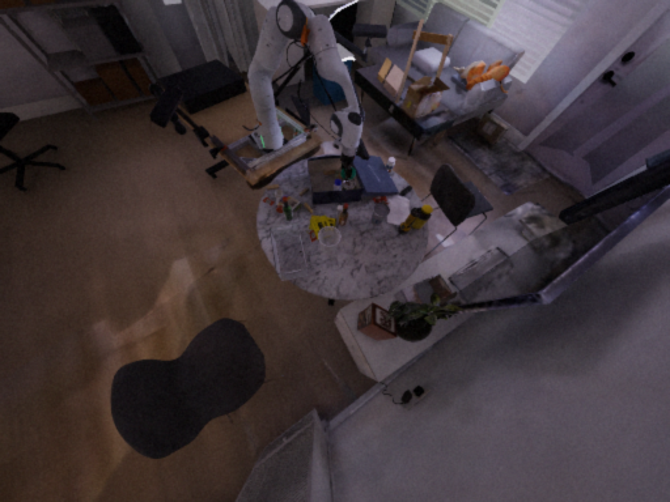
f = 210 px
the potted plant seen at column 412, row 332 distance from viewpoint ... 918mm
camera-to-black rectangular box seen at column 217, row 86 distance ... 1512mm
more distant: the blue box seen at column 316, row 175 or the snack box seen at column 376, row 317 ... the blue box
